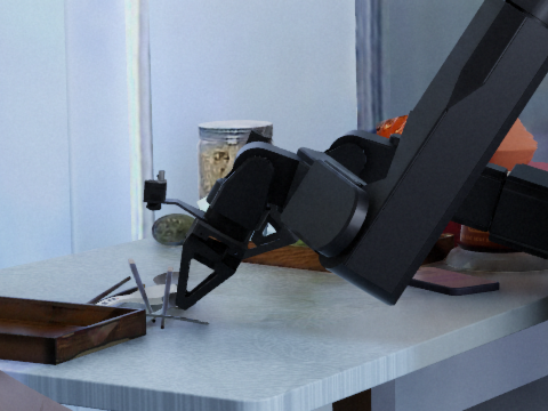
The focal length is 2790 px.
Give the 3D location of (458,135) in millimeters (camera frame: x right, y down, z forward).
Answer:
(192, -73, 2898)

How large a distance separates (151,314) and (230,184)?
7.30 inches

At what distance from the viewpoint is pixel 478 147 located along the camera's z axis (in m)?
2.91

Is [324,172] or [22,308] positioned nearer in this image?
[324,172]

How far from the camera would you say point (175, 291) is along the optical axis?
3.38 metres

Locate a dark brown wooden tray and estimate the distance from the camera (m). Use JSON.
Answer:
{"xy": [5, 315], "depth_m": 3.258}

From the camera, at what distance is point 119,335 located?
3118mm

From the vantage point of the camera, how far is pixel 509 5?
289.3cm

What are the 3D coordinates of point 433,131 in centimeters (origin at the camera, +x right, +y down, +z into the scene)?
(16.5, -7.6, 289.1)

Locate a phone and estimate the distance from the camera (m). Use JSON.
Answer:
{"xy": [449, 279], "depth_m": 3.451}

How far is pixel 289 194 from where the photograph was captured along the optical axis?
315.6cm

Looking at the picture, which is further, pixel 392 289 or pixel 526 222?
pixel 526 222

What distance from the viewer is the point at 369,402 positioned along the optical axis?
4.13 metres

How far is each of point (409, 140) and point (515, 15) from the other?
17.2cm

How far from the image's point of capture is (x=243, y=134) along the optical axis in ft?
12.60

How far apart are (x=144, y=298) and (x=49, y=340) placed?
32.9cm

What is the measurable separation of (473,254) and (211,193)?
0.51m

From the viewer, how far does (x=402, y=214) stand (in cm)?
290.5

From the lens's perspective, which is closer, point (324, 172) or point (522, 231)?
point (324, 172)
